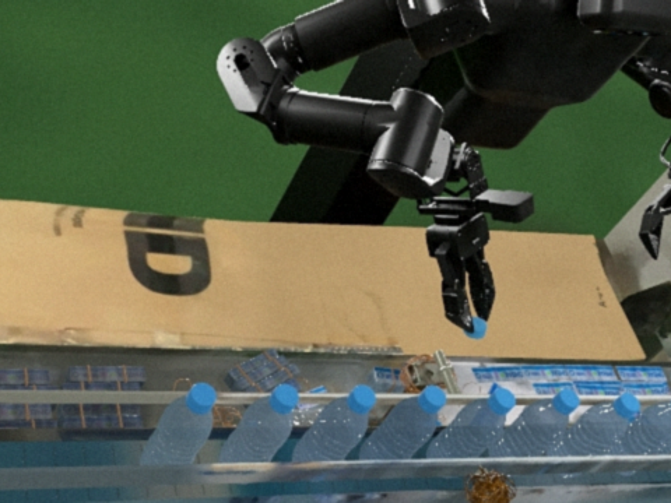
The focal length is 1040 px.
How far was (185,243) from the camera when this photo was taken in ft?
6.159

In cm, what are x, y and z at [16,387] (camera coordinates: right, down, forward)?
(-43.3, 18.5, 139.2)

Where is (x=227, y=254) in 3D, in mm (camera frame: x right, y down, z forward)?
(-199, 6, 1901)

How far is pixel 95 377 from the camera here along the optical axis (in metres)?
1.452

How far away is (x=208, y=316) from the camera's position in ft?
5.886

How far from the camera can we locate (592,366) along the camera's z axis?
6.293 feet

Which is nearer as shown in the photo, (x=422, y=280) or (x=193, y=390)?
(x=193, y=390)

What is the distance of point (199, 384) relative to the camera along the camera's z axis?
4.024 feet

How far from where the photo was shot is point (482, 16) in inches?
56.61

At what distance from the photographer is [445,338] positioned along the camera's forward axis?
198.8cm

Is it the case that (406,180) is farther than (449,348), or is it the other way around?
(449,348)

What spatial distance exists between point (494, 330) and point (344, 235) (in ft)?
1.144

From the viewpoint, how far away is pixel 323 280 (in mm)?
1958

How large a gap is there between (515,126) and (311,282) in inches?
18.85

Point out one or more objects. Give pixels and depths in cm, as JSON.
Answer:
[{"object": "bottle", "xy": [466, 435], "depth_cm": 144.2}]

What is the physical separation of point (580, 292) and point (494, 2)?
0.926 meters

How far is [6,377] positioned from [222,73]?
0.520 meters
